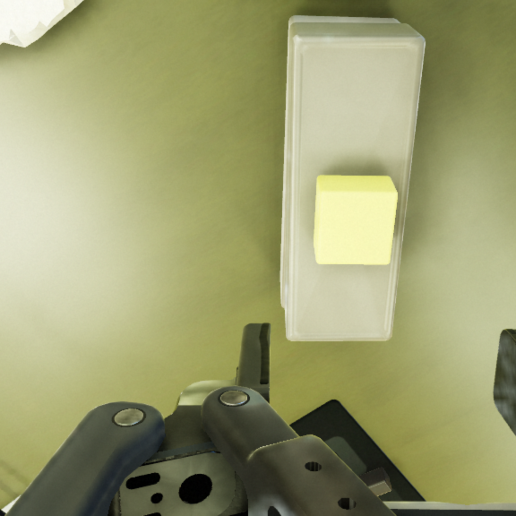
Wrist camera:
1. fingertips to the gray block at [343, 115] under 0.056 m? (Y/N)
N
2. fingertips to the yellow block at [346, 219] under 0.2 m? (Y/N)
Y
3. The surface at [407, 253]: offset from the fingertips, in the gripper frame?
right: 0.040 m, down: 0.018 m, forward: 0.155 m
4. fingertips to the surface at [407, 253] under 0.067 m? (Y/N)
N
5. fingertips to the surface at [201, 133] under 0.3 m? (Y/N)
Y
